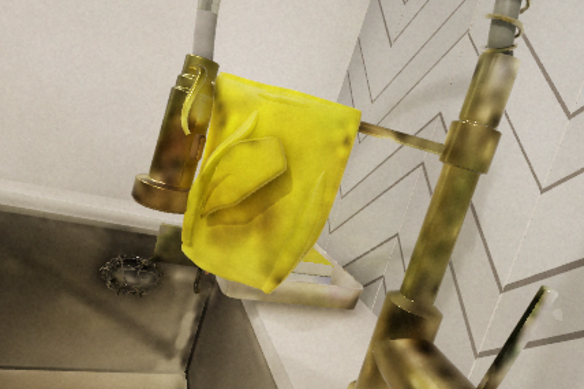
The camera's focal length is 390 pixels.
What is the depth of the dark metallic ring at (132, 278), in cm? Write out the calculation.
Physical span ≈ 4.8 cm
Edges: (132, 258), (132, 294)
Span in the image = 294 − 258 = 36 px
Depth = focal length × physical span ÷ span in the image = 390 × 4.8 ÷ 36 = 52.0 cm
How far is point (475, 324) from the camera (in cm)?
33.6
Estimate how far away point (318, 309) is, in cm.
42.8
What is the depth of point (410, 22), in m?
0.537
